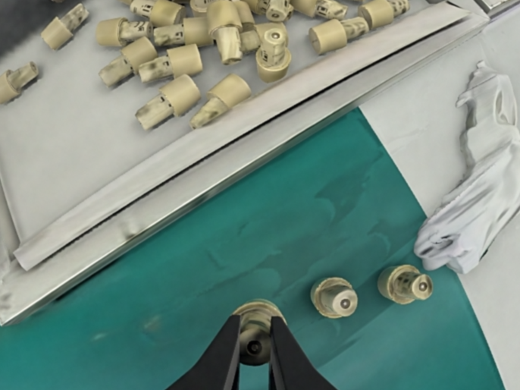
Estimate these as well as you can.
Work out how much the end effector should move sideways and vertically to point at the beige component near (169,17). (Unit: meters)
0.061 metres left and 0.111 metres up
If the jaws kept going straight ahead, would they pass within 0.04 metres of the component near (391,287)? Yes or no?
No
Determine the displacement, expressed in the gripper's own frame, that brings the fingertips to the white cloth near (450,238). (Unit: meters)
0.117 metres right, 0.018 metres down and 0.083 metres forward
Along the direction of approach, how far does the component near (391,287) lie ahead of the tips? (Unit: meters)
0.064 metres
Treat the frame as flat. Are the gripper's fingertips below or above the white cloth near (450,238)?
Below
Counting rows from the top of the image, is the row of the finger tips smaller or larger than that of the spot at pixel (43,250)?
Larger
